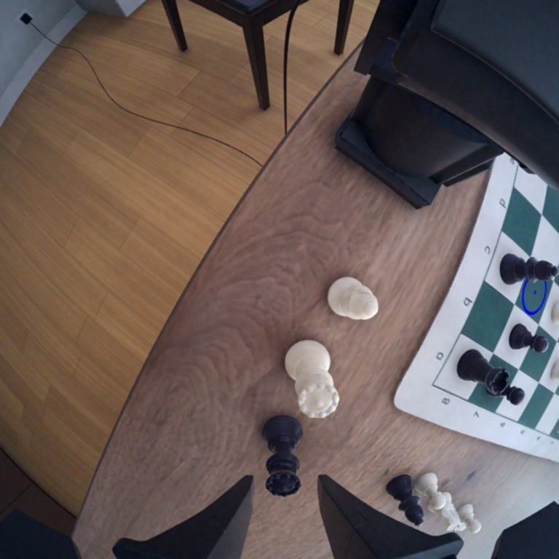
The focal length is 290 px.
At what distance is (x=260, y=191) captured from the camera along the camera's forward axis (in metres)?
0.16

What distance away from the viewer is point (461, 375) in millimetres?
155

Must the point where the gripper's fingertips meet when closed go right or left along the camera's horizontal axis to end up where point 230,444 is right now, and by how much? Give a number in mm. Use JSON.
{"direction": "left", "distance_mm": 35}

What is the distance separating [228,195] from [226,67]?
1.720 feet

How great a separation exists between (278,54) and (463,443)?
1205mm

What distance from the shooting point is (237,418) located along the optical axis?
0.538ft

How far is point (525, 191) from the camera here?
15.3 cm

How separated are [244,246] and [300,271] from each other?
0.112 ft

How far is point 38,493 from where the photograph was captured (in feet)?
2.93

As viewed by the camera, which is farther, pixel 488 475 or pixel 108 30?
pixel 108 30

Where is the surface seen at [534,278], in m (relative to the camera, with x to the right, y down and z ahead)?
(0.160, -0.001, 0.130)

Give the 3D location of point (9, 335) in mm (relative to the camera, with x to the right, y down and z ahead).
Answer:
(-1278, 264, 913)

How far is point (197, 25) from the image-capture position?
83.9cm

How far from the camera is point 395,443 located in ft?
0.54

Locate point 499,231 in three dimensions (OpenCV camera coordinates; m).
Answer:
(0.151, -0.033, 0.154)

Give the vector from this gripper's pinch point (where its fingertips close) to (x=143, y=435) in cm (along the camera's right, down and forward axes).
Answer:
(-9.9, 1.2, 4.9)

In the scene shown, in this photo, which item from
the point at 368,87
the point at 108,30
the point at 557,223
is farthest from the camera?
the point at 108,30

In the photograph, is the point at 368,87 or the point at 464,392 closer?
the point at 368,87

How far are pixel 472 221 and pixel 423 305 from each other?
0.07 metres

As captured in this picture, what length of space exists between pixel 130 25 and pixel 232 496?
162.2 centimetres

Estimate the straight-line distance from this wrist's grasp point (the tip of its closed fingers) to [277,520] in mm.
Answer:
105

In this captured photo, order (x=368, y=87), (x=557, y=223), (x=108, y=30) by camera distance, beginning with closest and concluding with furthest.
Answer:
(x=368, y=87), (x=557, y=223), (x=108, y=30)

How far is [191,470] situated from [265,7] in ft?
2.64

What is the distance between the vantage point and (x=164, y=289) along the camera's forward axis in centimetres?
90.2

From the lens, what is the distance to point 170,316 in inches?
6.32

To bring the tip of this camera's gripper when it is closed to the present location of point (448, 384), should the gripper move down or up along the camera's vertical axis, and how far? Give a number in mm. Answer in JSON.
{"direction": "up", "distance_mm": 28}

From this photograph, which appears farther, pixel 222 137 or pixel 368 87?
pixel 222 137
